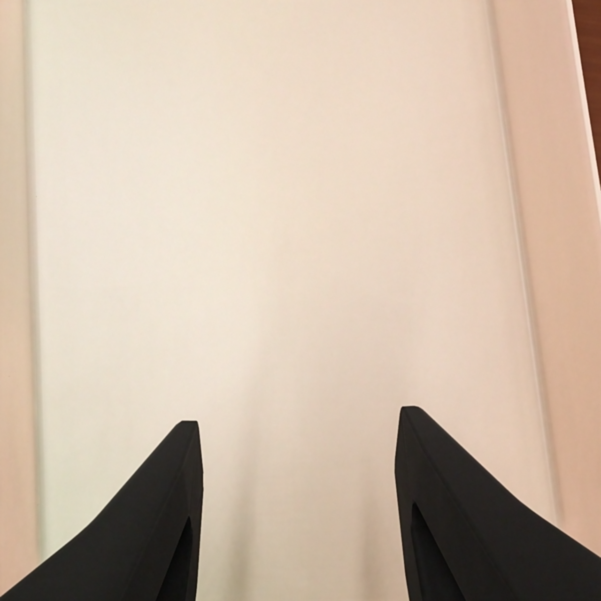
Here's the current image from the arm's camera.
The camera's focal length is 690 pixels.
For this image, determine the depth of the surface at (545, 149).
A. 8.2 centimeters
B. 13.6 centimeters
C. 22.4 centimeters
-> C. 22.4 centimeters
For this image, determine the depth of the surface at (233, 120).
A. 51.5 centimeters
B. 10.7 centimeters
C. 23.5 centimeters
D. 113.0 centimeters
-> C. 23.5 centimeters
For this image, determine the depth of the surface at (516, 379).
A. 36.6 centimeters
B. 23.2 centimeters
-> B. 23.2 centimeters
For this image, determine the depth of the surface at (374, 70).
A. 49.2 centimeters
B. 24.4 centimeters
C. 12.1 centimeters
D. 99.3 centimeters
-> B. 24.4 centimeters
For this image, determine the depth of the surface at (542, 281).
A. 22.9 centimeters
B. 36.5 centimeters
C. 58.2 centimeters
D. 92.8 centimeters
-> A. 22.9 centimeters
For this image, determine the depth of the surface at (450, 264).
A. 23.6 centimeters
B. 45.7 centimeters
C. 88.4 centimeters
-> A. 23.6 centimeters
